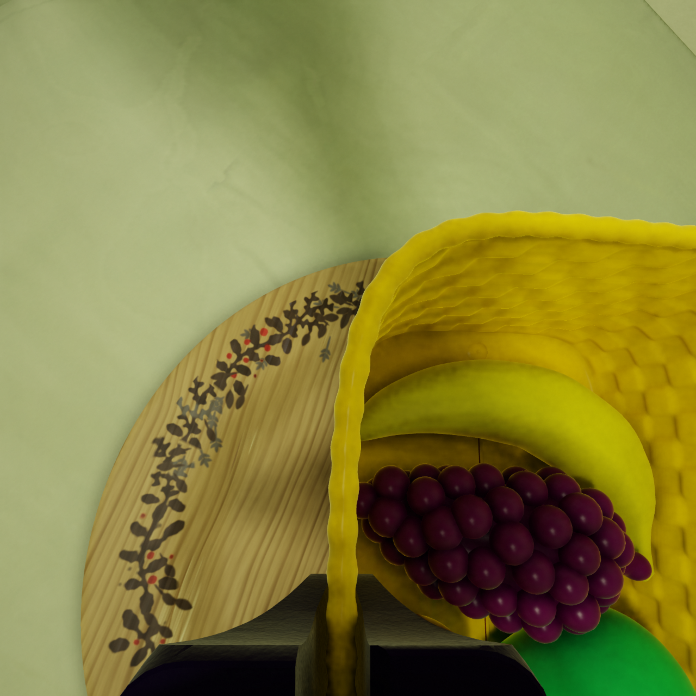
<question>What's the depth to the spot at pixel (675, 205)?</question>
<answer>28.5 centimeters</answer>
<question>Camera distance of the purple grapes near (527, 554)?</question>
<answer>14.7 centimeters</answer>
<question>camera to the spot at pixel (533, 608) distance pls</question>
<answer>14.9 centimeters</answer>
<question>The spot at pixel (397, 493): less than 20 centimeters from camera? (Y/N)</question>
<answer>Y</answer>
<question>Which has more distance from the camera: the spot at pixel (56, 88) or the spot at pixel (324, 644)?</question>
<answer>The spot at pixel (56, 88)</answer>
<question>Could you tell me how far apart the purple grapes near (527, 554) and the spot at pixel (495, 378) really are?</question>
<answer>6.3 centimeters</answer>
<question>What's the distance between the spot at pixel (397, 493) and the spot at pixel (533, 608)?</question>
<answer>5.9 centimeters</answer>
